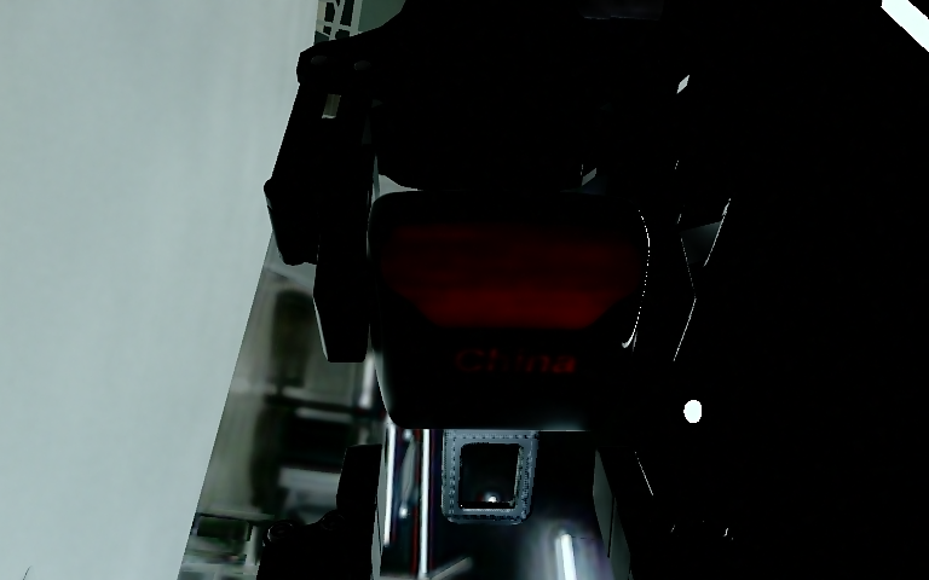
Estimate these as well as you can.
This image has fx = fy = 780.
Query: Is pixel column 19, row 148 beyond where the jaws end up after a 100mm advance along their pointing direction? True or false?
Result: true
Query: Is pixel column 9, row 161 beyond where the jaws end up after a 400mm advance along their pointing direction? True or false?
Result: false
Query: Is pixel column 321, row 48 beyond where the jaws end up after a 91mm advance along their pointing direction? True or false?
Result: false
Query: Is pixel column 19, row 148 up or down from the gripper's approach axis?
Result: up
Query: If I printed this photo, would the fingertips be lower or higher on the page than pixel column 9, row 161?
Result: lower
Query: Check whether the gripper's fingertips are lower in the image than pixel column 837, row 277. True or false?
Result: true
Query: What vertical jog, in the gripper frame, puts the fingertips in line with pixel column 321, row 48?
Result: 90mm up
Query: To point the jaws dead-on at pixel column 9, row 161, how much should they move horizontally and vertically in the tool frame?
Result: 196mm to the left, 23mm up
